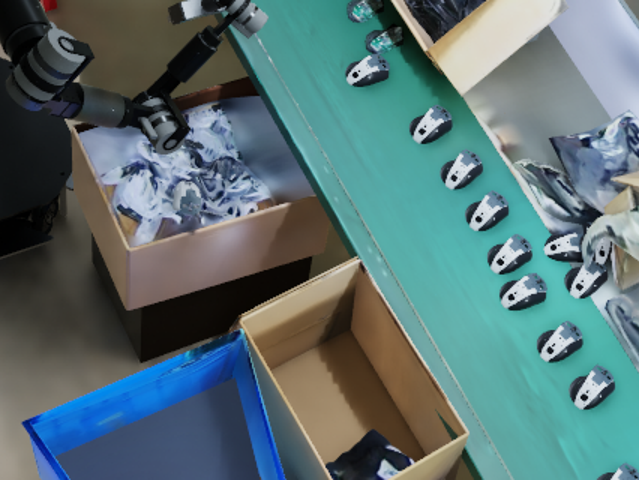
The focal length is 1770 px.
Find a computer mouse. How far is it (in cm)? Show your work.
Location: (516, 297)
Endpoints: (501, 301), (545, 284)
Apparent size = sqrt((545 - 501)**2 + (301 - 284)**2) = 47 px
Actual size ~ 11.4 cm
Distance = focal length * actual size / apparent size = 1770 * 11.4 / 47 = 429.3 cm
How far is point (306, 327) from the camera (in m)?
4.208
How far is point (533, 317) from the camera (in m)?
4.089
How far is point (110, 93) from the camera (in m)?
4.043
